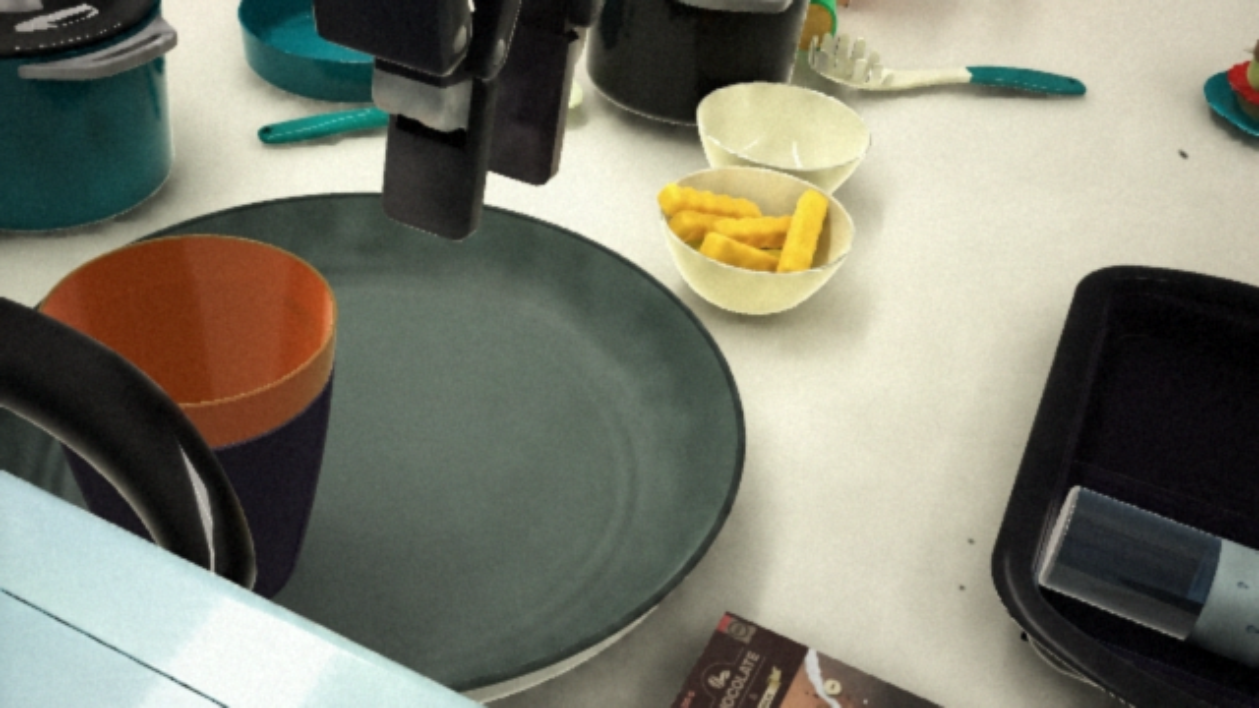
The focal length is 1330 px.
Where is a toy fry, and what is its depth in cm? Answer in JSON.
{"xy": [791, 252], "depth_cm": 54.4}
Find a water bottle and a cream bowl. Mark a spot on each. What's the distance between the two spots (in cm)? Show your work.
Water bottle: pixel (1159, 551), depth: about 42.7 cm
Cream bowl: pixel (801, 126), depth: about 66.0 cm
Difference across the image: about 19.5 cm
Depth difference = 66.0 - 42.7 = 23.3 cm
Distance = sqrt(difference across the image^2 + depth difference^2) = sqrt(19.5^2 + 23.3^2) = 30.4 cm
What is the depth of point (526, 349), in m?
0.52
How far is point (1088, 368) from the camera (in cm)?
52.0
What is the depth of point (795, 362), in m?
0.54
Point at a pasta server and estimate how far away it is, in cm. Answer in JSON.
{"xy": [1002, 75], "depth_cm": 75.4}
